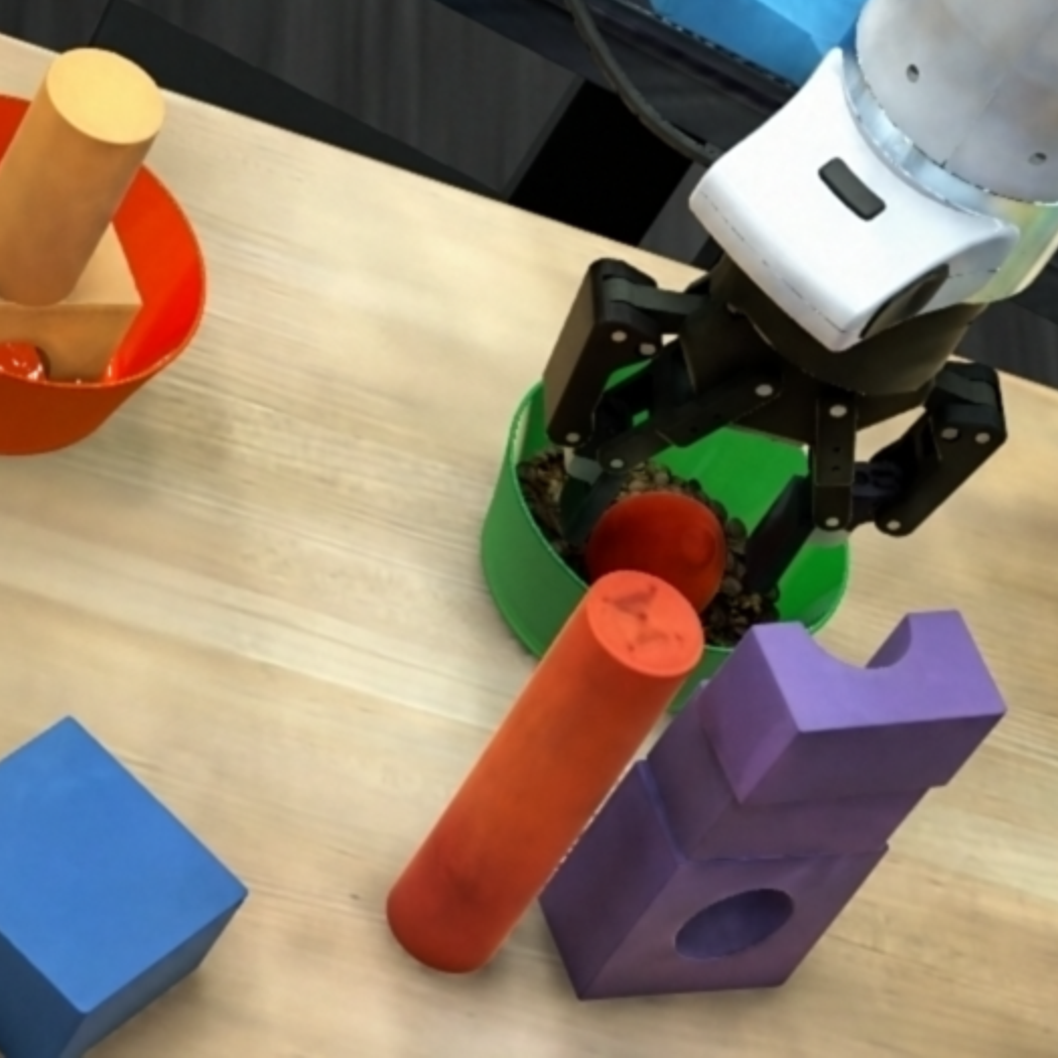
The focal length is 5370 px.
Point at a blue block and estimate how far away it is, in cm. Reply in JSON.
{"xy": [39, 841], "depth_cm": 151.9}
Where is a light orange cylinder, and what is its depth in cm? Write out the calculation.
Position in the image: (73, 170)
Opposite edges: (1, 297), (125, 58)
Size in pixels = sqrt((125 - 1)^2 + (297 - 58)^2) = 269 px
Physical size ≈ 8.5 cm
Distance = focal length * physical size / size in pixels = 5370 * 8.5 / 269 = 169.7 cm
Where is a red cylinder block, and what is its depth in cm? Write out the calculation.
Position in the image: (611, 718)
Opposite edges: (492, 738), (598, 808)
Size in pixels = sqrt((598 - 492)^2 + (808 - 738)^2) = 127 px
Physical size ≈ 3.7 cm
Distance = focal length * physical size / size in pixels = 5370 * 3.7 / 127 = 156.4 cm
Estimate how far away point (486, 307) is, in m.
1.80
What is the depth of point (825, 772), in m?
1.55
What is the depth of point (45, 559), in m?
1.64
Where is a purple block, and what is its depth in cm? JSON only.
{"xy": [607, 905], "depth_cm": 160.6}
